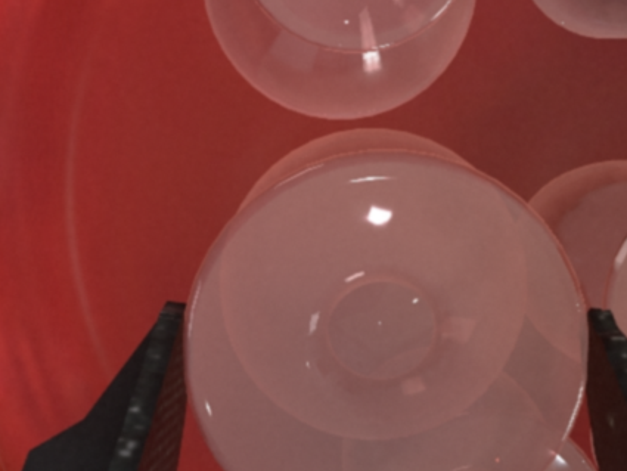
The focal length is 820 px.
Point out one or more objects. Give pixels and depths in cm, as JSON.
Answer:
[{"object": "clear glass", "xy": [363, 371], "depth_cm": 12.2}]

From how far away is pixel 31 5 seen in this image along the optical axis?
24.9 centimetres

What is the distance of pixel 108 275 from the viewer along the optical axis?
0.274 m

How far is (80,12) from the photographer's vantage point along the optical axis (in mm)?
258

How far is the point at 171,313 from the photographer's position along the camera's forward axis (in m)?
0.119

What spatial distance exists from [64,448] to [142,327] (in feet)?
0.589

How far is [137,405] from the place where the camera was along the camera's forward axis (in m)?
0.102

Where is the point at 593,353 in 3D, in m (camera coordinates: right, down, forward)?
(0.040, 0.017, 0.115)

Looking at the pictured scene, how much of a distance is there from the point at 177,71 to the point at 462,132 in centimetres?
9.4

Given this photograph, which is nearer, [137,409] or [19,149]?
[137,409]

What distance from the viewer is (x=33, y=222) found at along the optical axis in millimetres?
262

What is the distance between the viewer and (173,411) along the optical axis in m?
0.113

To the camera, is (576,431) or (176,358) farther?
(576,431)

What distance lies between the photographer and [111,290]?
27.5 centimetres

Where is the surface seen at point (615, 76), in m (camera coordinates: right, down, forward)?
(0.100, -0.053, 0.269)

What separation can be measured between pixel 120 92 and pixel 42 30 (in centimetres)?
2.9

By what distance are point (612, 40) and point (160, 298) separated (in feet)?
0.564

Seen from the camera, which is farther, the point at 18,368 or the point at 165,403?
the point at 18,368
